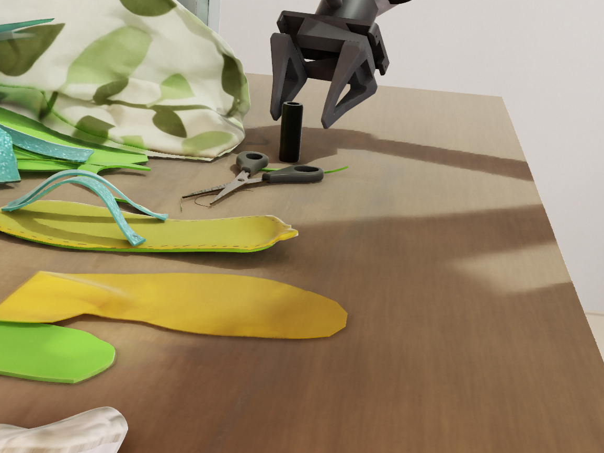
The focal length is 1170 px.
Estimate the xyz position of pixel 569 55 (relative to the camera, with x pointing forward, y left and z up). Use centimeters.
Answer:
(276.6, -63.7, 40.8)

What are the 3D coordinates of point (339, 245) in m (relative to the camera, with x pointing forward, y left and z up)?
(0.863, -0.027, -0.014)

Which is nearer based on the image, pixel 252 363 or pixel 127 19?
pixel 252 363

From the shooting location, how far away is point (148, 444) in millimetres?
551

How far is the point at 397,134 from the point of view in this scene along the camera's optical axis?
124.3cm

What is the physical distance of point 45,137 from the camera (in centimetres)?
105.0

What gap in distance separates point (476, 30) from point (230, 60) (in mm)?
1688

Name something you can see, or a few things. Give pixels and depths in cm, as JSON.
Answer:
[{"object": "yellow sandal", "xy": [246, 234], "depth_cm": 82.0}, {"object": "teal glitter strip", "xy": [56, 150], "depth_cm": 101.0}, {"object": "black thread spool", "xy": [296, 114], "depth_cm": 107.4}, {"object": "grey handled scissors", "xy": [258, 162], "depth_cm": 103.9}]

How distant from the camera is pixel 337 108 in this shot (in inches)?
43.04

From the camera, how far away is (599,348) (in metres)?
2.706

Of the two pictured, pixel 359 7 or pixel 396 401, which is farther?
pixel 359 7

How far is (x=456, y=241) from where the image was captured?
0.894m

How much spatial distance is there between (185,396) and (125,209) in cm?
33.0

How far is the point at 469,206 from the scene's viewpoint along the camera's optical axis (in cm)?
99.2

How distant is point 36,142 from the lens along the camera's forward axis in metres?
1.017

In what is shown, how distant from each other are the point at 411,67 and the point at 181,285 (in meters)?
2.127

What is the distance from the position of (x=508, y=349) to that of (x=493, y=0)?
7.094ft

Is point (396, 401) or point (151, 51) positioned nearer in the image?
point (396, 401)
